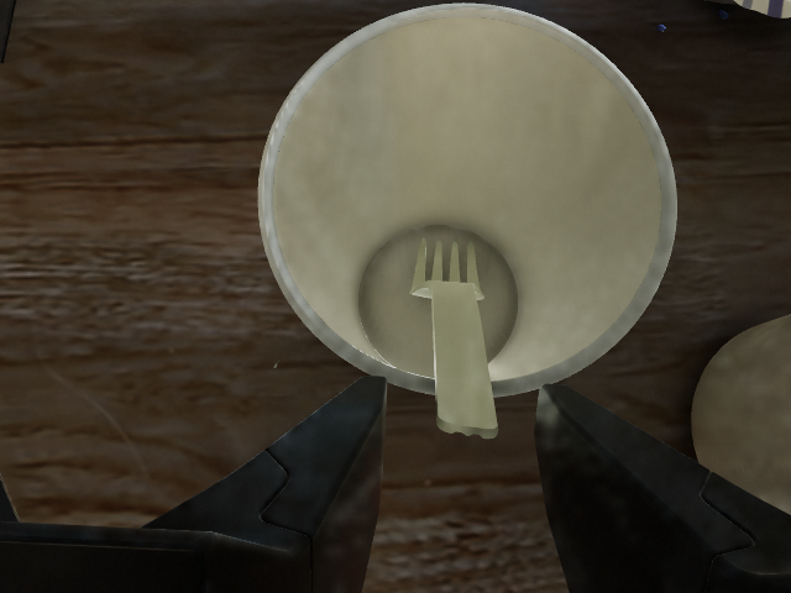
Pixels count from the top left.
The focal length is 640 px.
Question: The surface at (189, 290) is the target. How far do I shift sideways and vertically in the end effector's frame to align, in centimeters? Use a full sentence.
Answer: It's 9.6 centimeters left and 2.7 centimeters down in the gripper's frame.

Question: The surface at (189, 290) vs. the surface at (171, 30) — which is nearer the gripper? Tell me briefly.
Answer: That would be the surface at (189, 290).

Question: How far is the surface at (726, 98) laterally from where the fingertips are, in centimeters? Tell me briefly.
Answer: Around 12.0 centimeters right.

